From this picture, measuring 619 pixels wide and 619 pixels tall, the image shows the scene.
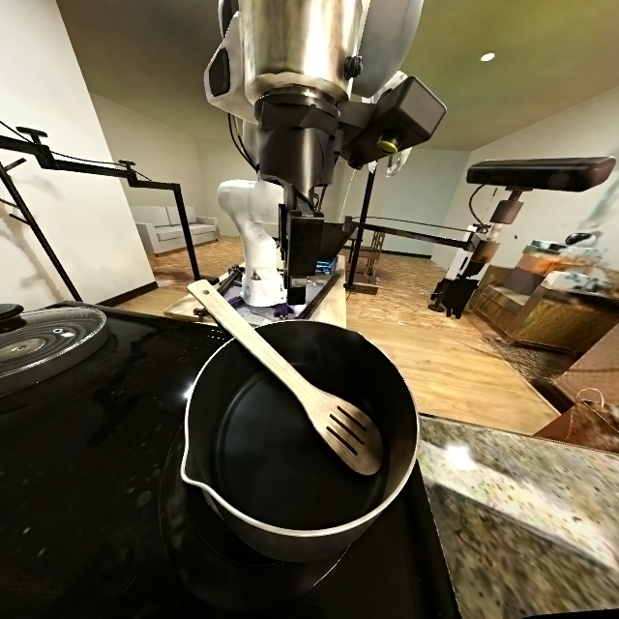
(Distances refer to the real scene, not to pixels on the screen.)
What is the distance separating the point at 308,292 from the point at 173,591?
821mm

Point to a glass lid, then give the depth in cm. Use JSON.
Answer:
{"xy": [35, 346], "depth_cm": 27.6}

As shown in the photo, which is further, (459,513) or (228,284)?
(228,284)

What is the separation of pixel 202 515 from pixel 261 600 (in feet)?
0.272

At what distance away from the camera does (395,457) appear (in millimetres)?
181

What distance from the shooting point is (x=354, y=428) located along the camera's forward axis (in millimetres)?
209

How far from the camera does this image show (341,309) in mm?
805

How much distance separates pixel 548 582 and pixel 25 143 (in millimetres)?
1098

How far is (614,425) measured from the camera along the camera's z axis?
93.5 cm

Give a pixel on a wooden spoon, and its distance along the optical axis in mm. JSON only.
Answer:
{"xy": [316, 410], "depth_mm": 207}

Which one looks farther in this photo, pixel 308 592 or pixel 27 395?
pixel 27 395

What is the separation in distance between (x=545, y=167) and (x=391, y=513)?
45.3cm

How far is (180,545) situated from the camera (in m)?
0.153

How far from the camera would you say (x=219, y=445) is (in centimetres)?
20.2

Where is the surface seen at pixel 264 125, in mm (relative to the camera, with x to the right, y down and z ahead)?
(-36, -146, 148)

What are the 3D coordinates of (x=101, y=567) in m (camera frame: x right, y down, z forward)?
(-0.160, 0.198, 0.144)

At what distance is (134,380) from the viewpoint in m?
0.285

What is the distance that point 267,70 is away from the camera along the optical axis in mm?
125

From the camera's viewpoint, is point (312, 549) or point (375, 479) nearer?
point (312, 549)
